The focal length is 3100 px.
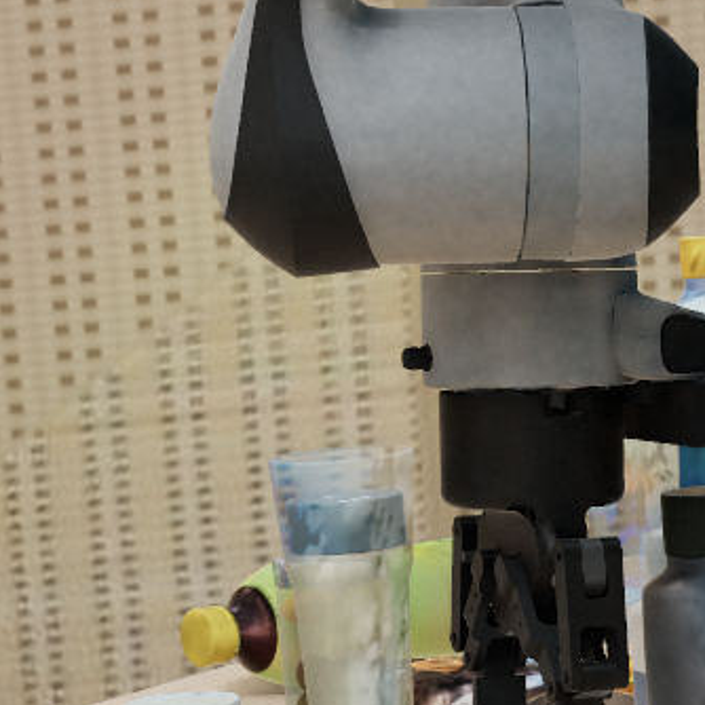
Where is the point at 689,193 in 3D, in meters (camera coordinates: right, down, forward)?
(0.125, -0.059, 1.156)

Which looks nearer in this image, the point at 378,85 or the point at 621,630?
the point at 378,85

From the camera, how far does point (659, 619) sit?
4.143ft

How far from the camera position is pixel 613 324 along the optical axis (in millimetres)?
1230

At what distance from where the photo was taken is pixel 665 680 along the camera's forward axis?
4.142ft

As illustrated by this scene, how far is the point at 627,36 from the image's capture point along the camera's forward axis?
3.738 ft

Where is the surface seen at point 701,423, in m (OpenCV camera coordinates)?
(0.139, 0.028, 1.236)

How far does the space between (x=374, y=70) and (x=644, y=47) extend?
0.100 metres

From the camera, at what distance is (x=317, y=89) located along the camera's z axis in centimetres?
111.9

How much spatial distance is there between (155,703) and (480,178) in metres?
0.319

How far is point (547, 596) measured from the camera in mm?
1231

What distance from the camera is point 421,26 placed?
1.140 metres

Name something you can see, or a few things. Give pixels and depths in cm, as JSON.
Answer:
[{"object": "clear container", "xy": [338, 646], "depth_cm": 122.8}]

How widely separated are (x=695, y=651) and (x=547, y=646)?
0.231 feet

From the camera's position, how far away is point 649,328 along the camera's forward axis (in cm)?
123.9

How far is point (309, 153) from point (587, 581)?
0.685 ft
